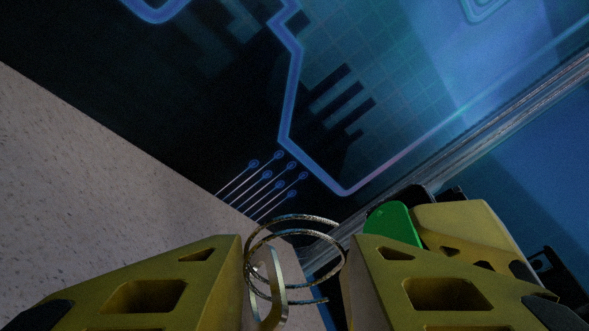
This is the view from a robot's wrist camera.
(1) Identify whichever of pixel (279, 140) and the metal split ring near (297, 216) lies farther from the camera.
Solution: pixel (279, 140)
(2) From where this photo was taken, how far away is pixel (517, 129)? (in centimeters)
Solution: approximately 82.8cm
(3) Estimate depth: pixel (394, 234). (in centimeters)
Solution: approximately 17.1cm
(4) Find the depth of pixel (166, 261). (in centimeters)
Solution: approximately 7.8cm
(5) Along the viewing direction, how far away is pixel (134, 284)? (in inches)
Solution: approximately 2.8in
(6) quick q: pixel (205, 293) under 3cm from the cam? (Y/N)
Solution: N
